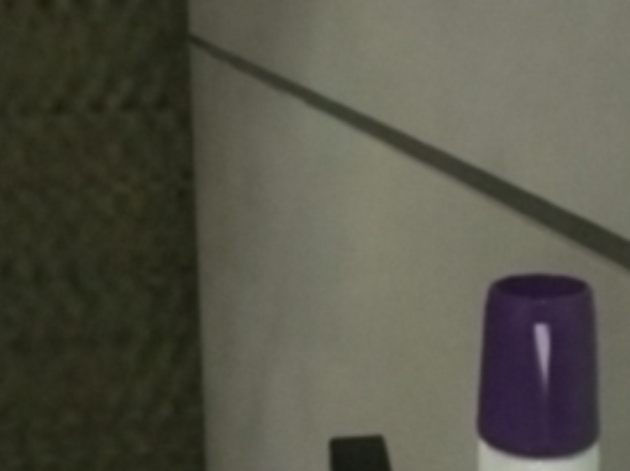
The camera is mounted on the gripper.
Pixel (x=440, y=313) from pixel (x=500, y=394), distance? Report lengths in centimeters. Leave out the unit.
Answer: 27.3
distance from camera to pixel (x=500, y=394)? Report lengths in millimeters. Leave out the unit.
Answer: 188
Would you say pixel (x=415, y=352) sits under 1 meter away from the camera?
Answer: yes
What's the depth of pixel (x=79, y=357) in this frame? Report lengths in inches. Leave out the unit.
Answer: 43.5
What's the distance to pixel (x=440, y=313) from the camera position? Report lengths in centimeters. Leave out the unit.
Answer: 46.0
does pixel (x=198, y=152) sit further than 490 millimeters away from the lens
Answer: yes
